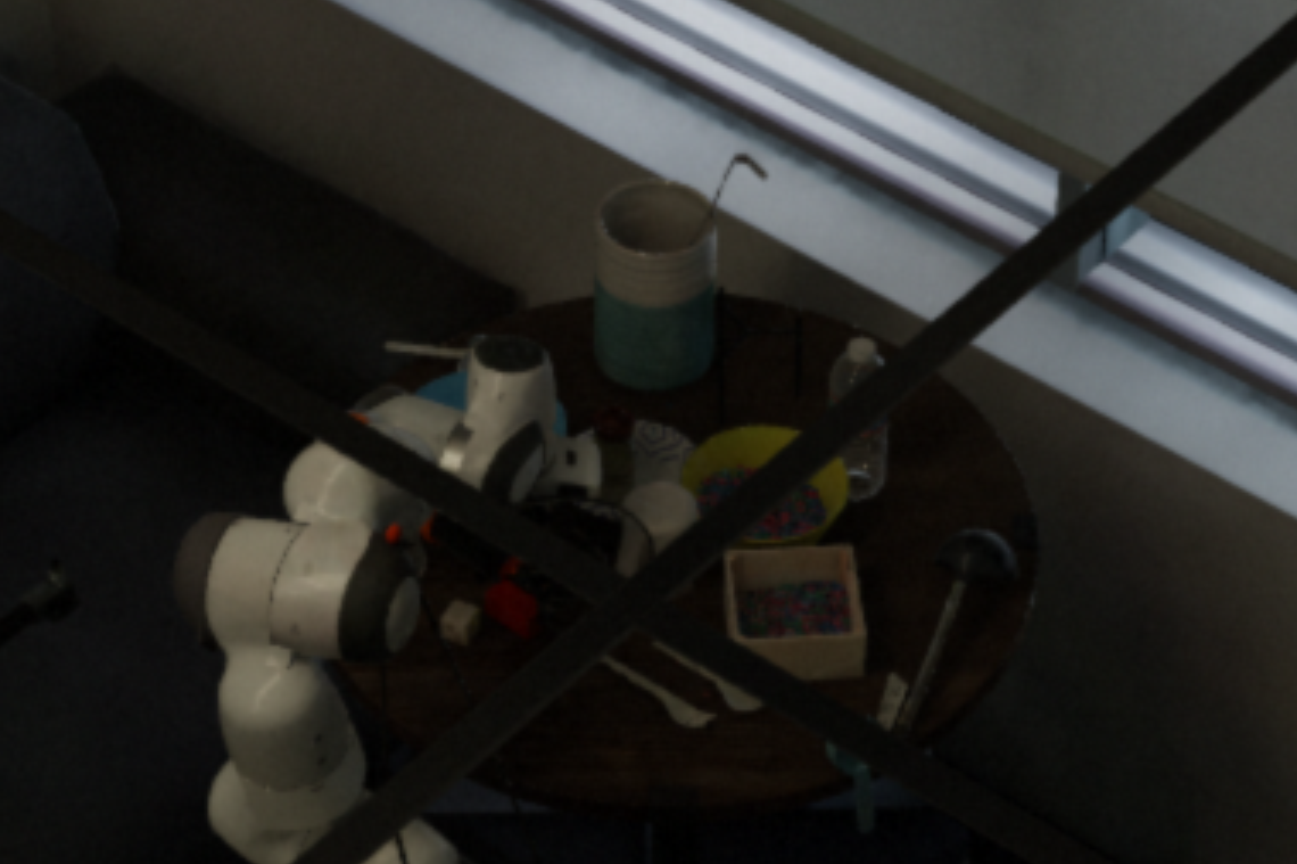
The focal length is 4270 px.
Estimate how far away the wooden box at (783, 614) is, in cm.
449.1
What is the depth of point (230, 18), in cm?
558.5
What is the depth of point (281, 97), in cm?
561.2
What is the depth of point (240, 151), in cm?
561.3
